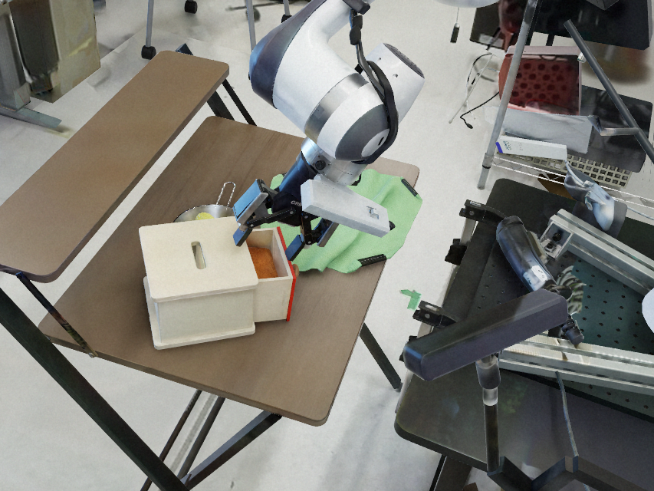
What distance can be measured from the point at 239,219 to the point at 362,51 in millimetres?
295

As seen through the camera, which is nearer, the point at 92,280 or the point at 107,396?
the point at 92,280

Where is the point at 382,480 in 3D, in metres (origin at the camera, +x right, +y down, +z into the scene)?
(0.129, 0.544, 1.746)

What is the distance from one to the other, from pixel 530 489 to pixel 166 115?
2.786 feet

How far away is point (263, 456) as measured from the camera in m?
1.766

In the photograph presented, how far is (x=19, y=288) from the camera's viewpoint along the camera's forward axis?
2.095m

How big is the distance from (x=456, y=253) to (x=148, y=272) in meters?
0.553

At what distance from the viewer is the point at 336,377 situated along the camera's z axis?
108.1cm

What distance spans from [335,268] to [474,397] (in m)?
0.335

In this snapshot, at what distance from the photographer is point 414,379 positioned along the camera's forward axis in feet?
3.395

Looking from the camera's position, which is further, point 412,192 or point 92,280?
point 412,192

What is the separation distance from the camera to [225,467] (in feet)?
5.698

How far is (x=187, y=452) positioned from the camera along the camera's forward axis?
1.758 m

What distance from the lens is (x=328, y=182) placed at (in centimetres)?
97.3

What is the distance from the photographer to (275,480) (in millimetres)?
1723

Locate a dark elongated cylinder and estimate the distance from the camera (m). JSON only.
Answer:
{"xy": [530, 265], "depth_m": 1.133}

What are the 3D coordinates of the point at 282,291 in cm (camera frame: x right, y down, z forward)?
(-6.5, 6.7, 110.3)

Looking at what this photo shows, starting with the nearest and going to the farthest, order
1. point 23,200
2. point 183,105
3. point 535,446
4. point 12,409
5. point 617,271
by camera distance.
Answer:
point 535,446, point 23,200, point 617,271, point 183,105, point 12,409

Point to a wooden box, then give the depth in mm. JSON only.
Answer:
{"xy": [200, 291], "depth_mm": 1032}
